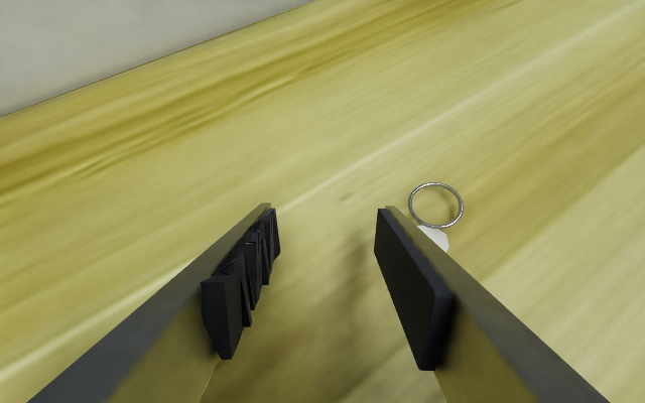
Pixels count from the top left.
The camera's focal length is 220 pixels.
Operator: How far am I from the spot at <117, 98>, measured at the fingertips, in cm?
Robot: 19.0
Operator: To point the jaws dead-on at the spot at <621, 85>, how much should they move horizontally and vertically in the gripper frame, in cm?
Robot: right by 21.0; up by 7.0
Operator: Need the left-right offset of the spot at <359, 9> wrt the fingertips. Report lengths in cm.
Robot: right by 2.8
